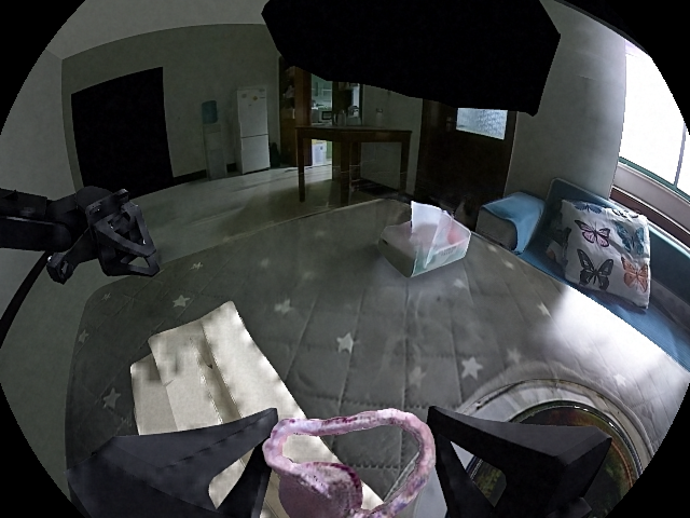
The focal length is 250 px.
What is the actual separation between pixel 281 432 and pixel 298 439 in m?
0.07

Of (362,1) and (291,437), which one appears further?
(291,437)

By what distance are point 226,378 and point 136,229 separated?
0.23 metres

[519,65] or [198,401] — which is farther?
[198,401]

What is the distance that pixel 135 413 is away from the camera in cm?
13.6

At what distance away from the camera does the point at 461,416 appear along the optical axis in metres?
0.07

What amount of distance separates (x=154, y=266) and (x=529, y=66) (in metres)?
0.33

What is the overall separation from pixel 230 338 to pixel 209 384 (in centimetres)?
4.7

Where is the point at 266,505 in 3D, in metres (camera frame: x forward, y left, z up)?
(0.093, 0.046, -0.146)

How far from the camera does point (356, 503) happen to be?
0.198 ft

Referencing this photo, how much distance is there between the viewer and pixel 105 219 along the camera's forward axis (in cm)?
19.3

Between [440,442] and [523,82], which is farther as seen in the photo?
[440,442]

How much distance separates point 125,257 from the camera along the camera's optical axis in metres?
0.23

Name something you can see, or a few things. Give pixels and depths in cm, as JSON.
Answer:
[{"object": "pink looped band", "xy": [313, 491], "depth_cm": 6.3}]

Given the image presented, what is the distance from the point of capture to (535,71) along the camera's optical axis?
0.009 metres

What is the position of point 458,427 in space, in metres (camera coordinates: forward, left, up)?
(0.065, -0.038, -0.056)

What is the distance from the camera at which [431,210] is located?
33.7 centimetres

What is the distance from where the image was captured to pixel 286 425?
0.09 m
